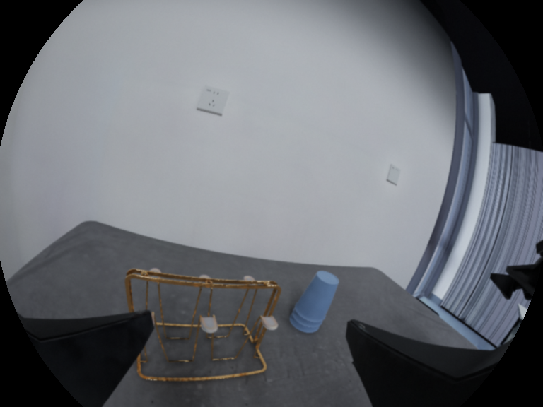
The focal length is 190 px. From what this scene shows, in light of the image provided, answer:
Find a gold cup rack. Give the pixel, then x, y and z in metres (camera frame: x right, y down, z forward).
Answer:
[206,323], at (-0.079, 0.148, 0.193)

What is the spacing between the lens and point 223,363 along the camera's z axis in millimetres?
252

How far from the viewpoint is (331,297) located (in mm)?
382

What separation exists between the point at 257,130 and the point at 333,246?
1.910 ft

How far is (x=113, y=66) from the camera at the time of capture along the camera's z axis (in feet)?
1.261

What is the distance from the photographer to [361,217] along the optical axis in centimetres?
82.1

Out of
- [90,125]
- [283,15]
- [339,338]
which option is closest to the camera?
[339,338]

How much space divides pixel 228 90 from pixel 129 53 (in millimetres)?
427

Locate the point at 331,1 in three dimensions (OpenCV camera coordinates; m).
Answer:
(0.284, -0.962, 0.504)

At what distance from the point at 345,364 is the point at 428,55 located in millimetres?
1740

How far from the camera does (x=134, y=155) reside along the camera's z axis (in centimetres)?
50.6

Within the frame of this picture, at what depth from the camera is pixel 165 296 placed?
0.365m

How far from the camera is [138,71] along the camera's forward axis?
428mm

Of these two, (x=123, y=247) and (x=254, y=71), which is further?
(x=254, y=71)

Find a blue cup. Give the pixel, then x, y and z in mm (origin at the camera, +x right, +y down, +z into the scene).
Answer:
(322, 285), at (110, 179, 379)

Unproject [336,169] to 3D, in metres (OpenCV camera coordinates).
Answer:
(0.260, -0.133, 0.720)

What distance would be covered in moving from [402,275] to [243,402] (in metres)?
1.386

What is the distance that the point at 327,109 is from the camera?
0.646 meters
